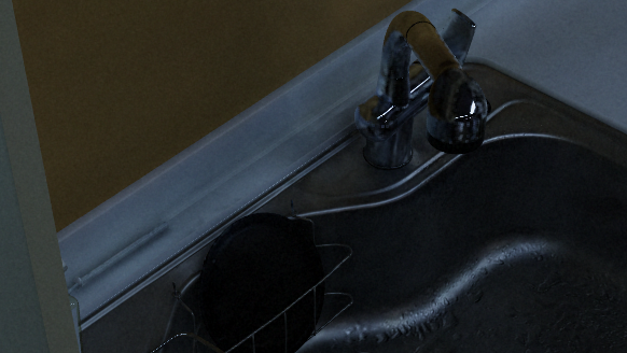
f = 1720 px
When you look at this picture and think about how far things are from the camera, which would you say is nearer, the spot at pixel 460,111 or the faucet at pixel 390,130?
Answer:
the spot at pixel 460,111
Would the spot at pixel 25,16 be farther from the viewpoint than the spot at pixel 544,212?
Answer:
no
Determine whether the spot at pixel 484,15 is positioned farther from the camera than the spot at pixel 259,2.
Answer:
yes
